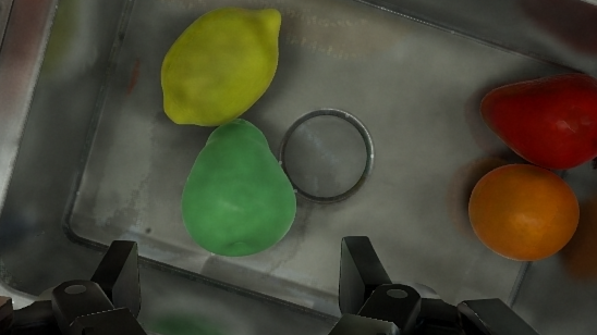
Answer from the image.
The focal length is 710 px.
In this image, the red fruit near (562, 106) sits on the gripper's right.
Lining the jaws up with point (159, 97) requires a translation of 3.7 centimeters to the left and 3.2 centimeters up.
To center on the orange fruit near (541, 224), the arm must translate right.
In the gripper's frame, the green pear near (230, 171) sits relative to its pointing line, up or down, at 1.1 centimeters up.
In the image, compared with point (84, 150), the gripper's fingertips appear lower.
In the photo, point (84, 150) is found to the left of the gripper.
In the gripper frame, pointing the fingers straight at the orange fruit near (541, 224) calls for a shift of 12.0 centimeters to the right and 1.1 centimeters down.
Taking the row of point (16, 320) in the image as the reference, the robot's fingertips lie above it.
